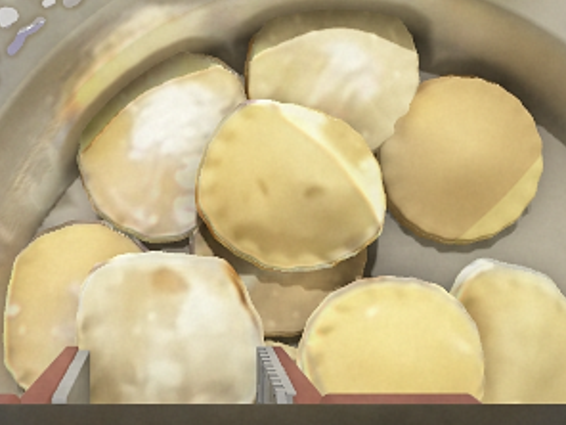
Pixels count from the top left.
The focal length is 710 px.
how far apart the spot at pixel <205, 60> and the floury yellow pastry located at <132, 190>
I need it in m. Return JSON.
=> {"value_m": 0.044}
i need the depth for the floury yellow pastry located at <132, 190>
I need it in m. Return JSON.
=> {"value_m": 0.205}
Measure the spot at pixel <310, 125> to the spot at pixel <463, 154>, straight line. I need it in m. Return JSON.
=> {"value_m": 0.046}
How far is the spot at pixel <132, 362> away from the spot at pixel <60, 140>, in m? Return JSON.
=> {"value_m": 0.066}
